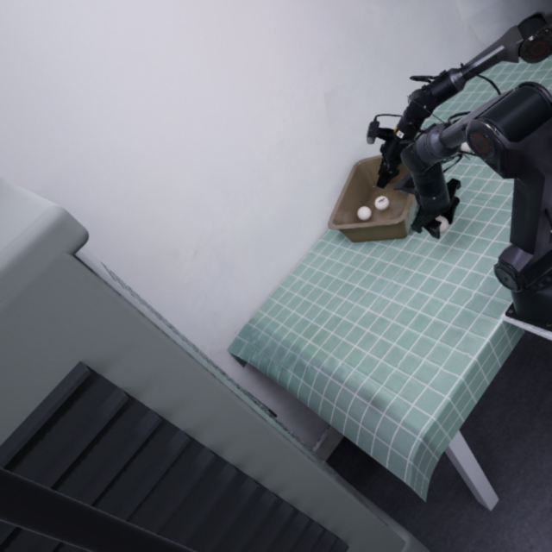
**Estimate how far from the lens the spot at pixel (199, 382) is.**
0.487 m.

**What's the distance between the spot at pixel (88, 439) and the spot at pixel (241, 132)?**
0.873 m.

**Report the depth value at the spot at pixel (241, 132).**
1.101 m.

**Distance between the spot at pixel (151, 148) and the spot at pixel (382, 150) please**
0.593 m.

